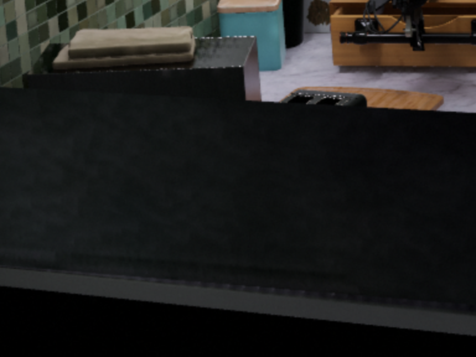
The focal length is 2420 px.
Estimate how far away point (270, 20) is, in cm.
474.3
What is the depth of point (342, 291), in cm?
363.7
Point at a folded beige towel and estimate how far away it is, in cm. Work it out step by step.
Position in the image: (99, 46)
Endpoints: (60, 50), (194, 43)
Size in the image = √((194 − 60)² + (50 − 43)²) = 134 px
True size ≈ 23.3 cm
Depth = focal length × true size ÷ size in the image = 2420 × 23.3 ÷ 134 = 420.8 cm
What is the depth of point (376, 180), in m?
3.562
